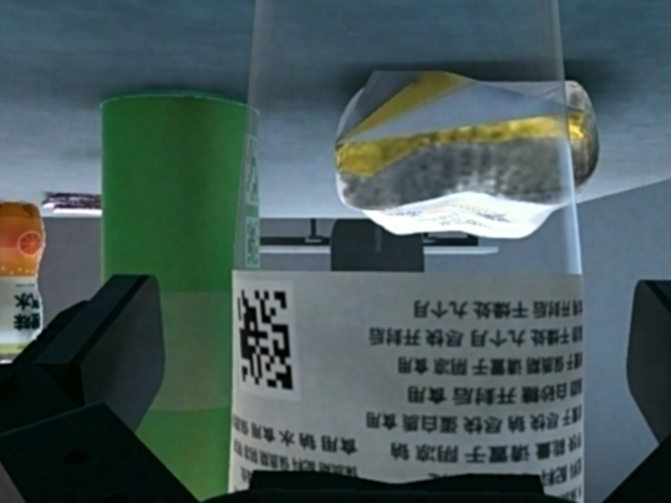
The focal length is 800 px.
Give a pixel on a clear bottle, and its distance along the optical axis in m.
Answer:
(440,94), 0.123 m

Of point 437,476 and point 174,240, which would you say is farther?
point 174,240

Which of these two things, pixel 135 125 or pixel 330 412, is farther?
pixel 135 125

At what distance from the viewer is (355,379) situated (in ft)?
0.411

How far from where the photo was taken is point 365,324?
0.407ft

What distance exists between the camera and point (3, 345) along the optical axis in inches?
35.27

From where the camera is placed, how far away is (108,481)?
0.248 ft

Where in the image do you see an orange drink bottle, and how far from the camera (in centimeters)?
(23, 234), 89.5 centimeters

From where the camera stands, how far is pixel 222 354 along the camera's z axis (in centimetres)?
32.0

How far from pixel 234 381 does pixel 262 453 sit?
0.051 ft

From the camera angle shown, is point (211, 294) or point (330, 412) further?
point (211, 294)

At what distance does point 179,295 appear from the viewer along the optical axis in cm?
31.4

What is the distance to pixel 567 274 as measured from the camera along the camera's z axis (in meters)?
0.127

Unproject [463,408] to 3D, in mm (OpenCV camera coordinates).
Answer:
(19, 24, 121)

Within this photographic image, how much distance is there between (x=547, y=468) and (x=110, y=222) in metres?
0.239

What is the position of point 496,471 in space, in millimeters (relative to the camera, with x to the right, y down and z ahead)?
(24, 33, 121)

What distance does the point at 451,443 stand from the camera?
4.76 inches

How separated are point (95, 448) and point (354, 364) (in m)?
0.052
